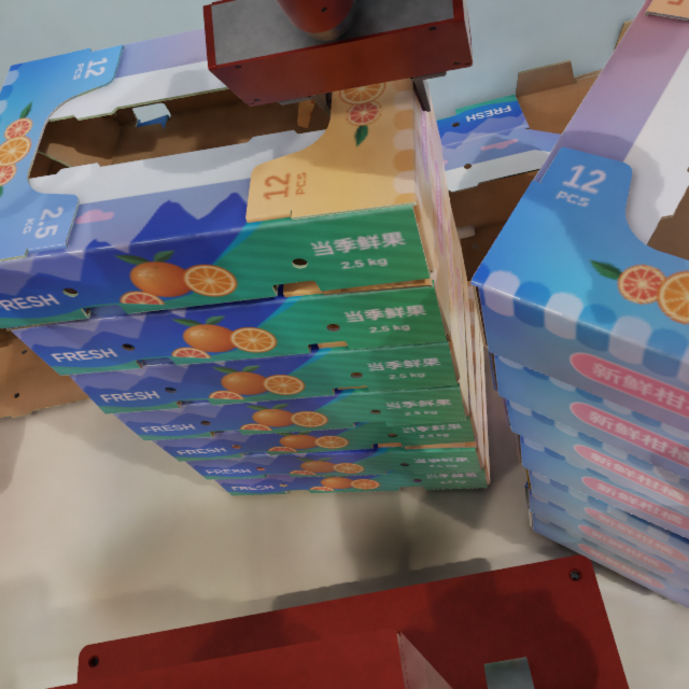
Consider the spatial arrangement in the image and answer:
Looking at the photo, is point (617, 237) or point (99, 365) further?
point (99, 365)

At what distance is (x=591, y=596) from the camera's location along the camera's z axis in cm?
73.9

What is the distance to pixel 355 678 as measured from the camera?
242mm

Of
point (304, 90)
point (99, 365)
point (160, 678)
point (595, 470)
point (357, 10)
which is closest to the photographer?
point (160, 678)

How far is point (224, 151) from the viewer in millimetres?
600

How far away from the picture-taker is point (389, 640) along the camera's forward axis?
0.24 metres

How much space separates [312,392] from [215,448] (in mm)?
235

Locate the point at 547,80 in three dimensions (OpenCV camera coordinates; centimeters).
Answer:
(29.5, -38.4, 108.5)

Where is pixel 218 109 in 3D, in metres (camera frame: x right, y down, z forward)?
(-0.130, -0.241, 0.766)

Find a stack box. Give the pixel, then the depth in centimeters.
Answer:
(673, 544), 74.7 centimeters

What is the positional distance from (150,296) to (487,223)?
32.27 inches

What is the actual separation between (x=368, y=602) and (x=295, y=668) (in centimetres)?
56.4

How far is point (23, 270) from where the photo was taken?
1.982 ft

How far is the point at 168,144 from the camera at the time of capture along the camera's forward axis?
75.6 cm

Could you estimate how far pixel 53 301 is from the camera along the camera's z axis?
64.1cm

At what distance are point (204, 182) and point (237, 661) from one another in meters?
0.41

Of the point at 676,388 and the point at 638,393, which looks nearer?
the point at 676,388

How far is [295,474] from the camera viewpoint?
3.429ft
